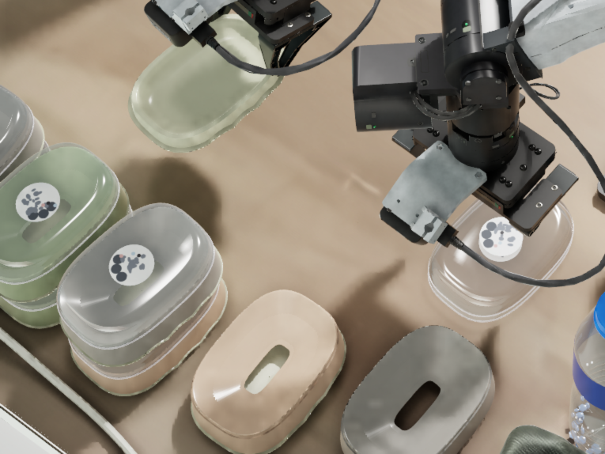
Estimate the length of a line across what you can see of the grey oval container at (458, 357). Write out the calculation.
Actual size: about 11.6 cm
Edges: (355, 389), (494, 389)
Size in the image = 494 - 355 = 139 px
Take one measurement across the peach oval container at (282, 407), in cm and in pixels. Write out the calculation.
Actual size: about 14.1 cm
Edges: (214, 438), (318, 305)
Size in the image = sqrt((318 - 214)^2 + (438 - 305)^2) = 169 px
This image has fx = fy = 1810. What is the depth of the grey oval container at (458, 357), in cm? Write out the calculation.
Distance = focal length * actual size / size in the image = 1810 * 11.6 / 139 = 151.1 cm
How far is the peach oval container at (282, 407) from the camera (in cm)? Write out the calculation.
Distance = focal length * actual size / size in the image = 1810 * 14.1 / 169 = 151.0 cm
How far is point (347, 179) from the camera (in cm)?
165.3
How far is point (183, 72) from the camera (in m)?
1.587
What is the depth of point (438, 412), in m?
1.506
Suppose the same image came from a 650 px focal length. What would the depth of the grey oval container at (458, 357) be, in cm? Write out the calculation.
Distance = focal length * actual size / size in the image = 650 * 11.6 / 139 = 54.2 cm
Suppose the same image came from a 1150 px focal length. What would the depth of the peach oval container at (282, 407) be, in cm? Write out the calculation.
Distance = focal length * actual size / size in the image = 1150 * 14.1 / 169 = 95.9 cm
